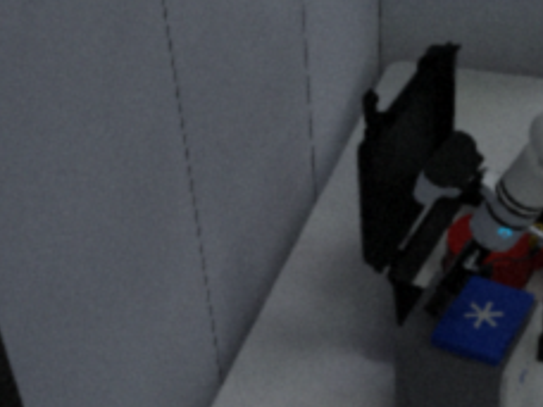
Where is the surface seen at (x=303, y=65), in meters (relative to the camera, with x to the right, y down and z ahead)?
(0.047, -0.203, 1.759)

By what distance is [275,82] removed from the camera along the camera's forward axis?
5.420 feet

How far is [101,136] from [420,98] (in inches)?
24.44

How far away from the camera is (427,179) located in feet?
4.179

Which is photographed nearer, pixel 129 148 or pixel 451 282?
pixel 129 148

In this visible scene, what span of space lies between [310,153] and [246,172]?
0.924 feet

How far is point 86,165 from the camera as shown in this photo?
3.826ft

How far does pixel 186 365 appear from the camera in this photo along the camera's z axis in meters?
1.514

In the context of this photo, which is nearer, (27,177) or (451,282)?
(27,177)

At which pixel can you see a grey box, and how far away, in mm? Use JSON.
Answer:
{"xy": [475, 391], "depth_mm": 1424}

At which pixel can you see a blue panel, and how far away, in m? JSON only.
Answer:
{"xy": [467, 317], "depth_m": 1.434}

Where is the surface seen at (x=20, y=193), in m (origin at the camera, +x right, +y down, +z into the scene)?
(-0.225, -0.008, 1.052)

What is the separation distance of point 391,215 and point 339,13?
0.395 m

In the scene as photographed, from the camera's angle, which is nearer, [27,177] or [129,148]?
[27,177]

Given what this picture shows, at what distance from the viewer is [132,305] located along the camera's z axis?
52.11 inches

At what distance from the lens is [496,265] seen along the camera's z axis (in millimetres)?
1624

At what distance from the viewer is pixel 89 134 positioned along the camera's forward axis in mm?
1161

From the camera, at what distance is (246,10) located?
1.506m

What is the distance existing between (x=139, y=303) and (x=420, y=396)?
0.385m
